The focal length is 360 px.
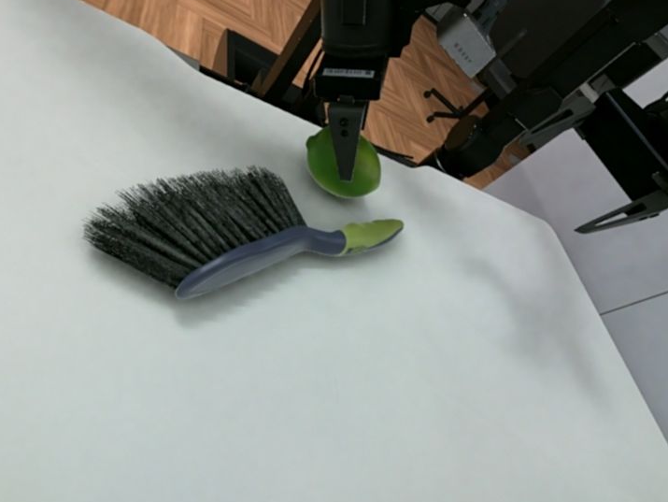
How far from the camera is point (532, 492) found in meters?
0.34

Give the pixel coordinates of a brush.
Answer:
(214,248)

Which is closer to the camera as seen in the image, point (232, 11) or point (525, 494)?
point (525, 494)

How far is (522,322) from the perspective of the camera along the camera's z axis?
49.5cm

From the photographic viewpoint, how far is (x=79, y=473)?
0.550 ft

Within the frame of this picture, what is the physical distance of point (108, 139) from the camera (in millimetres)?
265

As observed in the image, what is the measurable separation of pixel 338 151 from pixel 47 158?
8.08 inches

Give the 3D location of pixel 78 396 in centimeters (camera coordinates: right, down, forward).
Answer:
(-13.2, 7.5, 18.1)

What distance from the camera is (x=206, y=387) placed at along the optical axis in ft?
0.72

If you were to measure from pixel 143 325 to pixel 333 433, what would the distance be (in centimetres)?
14.8

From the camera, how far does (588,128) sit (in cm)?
37.0

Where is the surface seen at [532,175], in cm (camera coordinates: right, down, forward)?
(47.3, -18.0, 86.9)

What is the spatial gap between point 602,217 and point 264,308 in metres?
0.30

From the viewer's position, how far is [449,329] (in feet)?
1.29

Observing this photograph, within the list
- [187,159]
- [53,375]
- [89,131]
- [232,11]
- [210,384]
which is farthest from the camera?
[232,11]

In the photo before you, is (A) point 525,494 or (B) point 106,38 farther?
(A) point 525,494

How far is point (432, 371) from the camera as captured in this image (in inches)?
13.54

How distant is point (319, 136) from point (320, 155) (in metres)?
0.02
